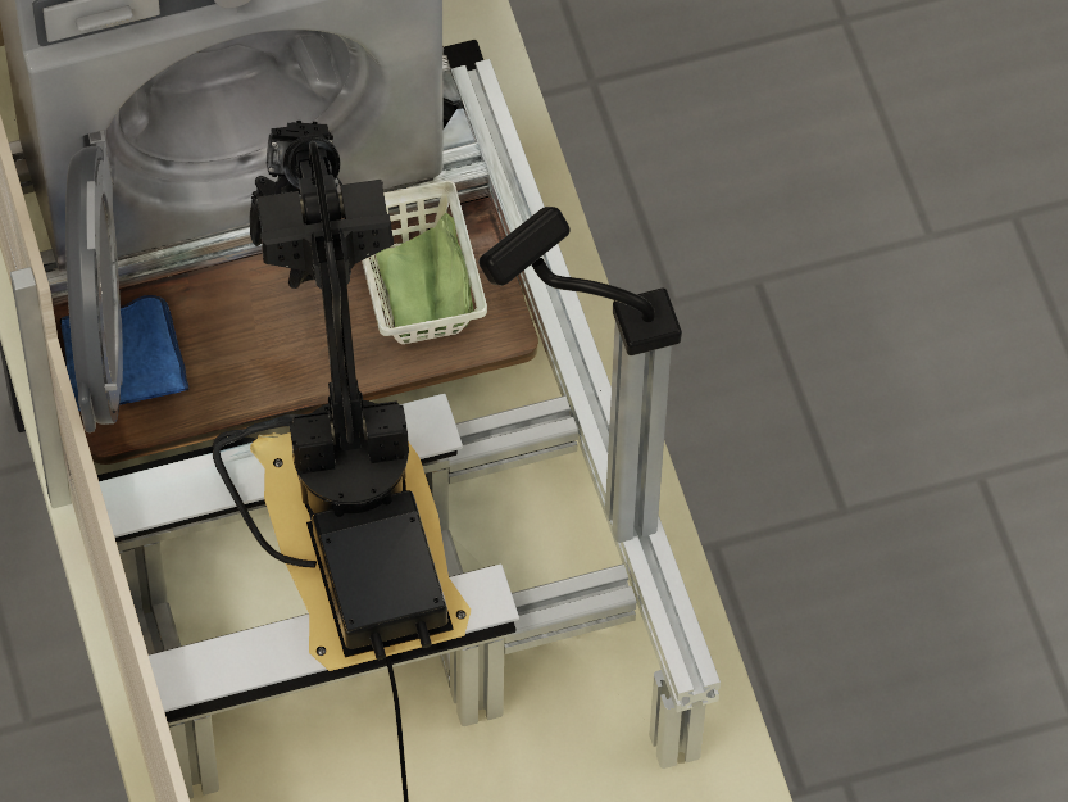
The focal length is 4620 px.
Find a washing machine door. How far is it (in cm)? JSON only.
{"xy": [81, 226], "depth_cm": 385.5}
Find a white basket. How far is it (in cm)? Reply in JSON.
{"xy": [419, 191], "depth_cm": 418.6}
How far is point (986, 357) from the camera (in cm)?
512.9
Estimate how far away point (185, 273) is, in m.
4.213
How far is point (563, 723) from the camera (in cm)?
413.1
